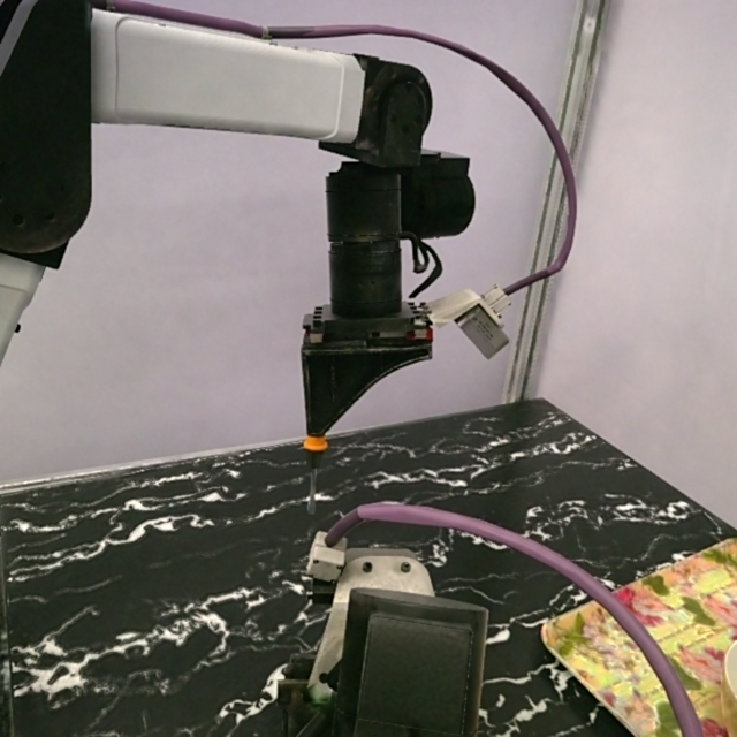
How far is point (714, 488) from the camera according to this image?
0.80 m

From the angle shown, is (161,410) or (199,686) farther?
(161,410)

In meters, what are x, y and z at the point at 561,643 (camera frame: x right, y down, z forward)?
(0.160, 0.228, 0.583)

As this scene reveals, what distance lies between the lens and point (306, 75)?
17.25 inches

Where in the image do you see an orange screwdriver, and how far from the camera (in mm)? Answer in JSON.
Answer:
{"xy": [314, 448], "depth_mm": 576}

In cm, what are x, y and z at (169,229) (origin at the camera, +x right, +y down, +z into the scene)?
(-20.6, -14.4, 72.8)

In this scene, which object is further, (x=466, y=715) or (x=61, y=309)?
(x=61, y=309)

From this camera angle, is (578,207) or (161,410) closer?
(161,410)

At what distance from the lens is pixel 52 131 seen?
34.6 cm

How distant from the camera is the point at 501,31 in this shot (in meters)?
0.80

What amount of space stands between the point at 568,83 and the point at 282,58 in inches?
21.50

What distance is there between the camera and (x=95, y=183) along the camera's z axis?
26.67 inches

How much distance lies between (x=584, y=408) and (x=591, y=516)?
23.2 cm

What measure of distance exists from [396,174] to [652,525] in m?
0.48

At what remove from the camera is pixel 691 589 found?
25.95 inches

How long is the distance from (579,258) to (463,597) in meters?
0.50

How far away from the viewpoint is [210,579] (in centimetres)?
62.1

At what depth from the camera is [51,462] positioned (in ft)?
2.54
